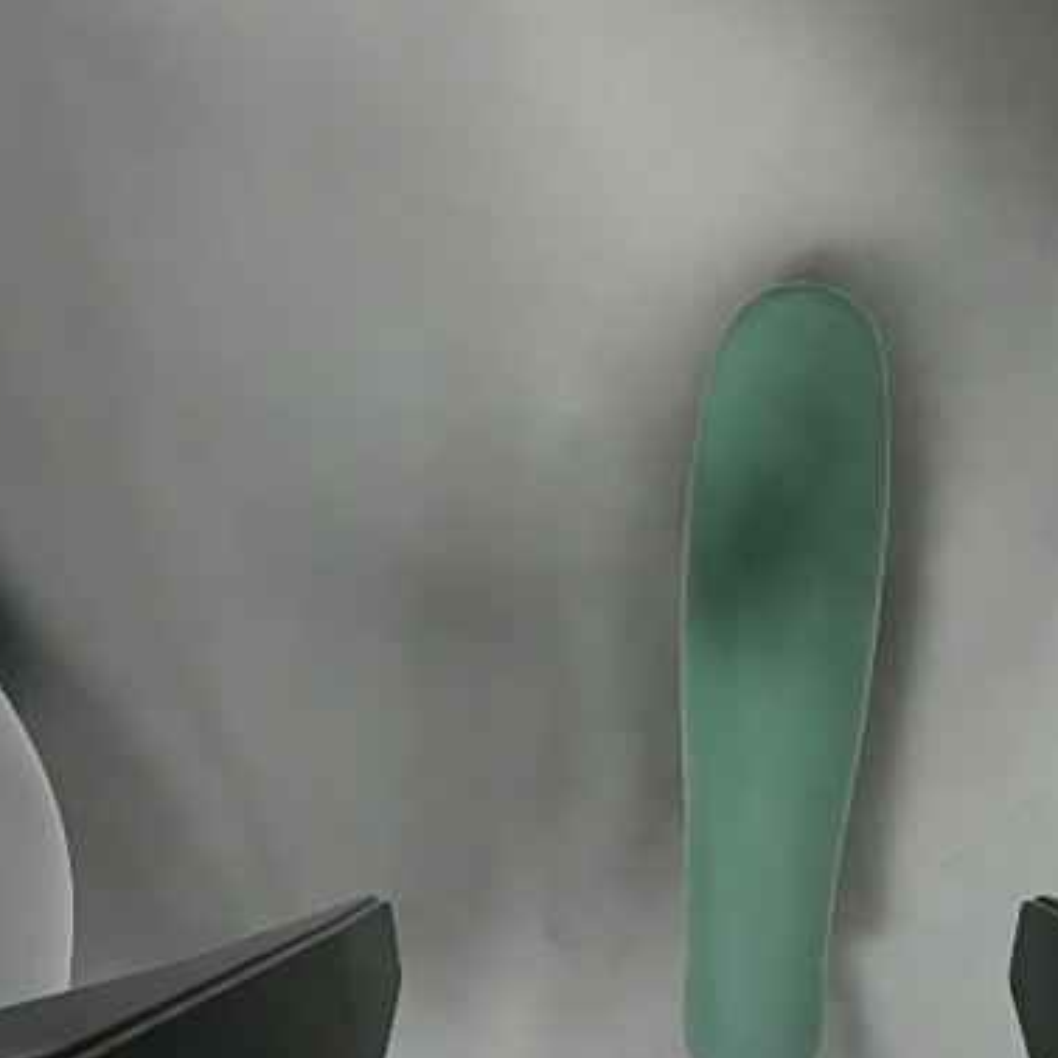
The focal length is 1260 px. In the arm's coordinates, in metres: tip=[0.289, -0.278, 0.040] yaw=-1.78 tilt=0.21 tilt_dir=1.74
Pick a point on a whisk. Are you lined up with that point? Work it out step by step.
Whisk: at (804, 585)
Where the gripper would land: (752, 693)
Offset right in the image ≈ 0.005 m
Offset up in the image ≈ 0.015 m
Image right, in the arm's axes = (cos(yaw), sin(yaw)) = (cos(-1.78), sin(-1.78)) = (-0.208, -0.978)
Image up, in the arm's axes = (-sin(yaw), cos(yaw)) = (0.978, -0.208)
Move = offset right · image right + offset up · image up = 0.005 · (-0.208, -0.978) + 0.015 · (0.978, -0.208) = (0.014, -0.008) m
Goal = tip + move = (0.289, -0.278) + (0.014, -0.008) = (0.303, -0.286) m
Distance to move = √(0.014² + (-0.008)²) = 0.016 m
Lined up (within 0.02 m)? 0.016 < 0.02, so yes
